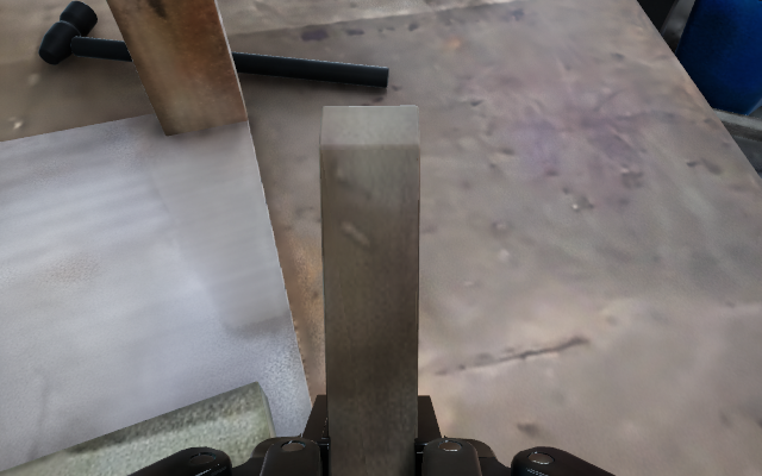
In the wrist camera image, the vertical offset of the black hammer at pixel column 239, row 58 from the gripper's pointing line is 17 cm up.
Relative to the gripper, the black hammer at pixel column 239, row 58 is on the left.
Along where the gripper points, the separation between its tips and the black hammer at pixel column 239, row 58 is 24 cm.
